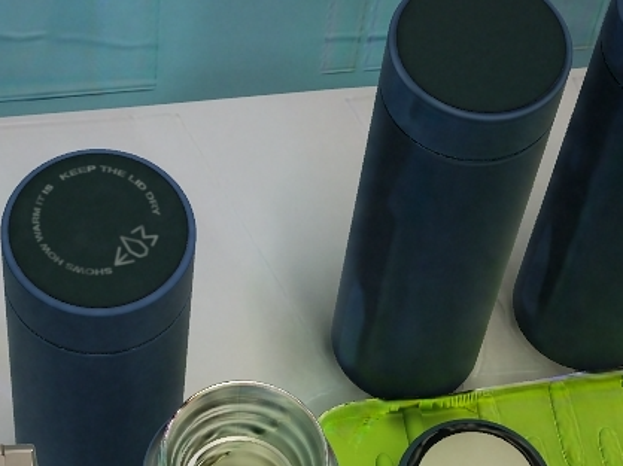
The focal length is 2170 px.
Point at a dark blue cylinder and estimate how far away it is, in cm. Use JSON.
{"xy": [67, 285], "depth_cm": 68.8}
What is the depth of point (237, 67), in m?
0.996
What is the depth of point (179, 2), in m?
0.947
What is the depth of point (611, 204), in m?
0.814
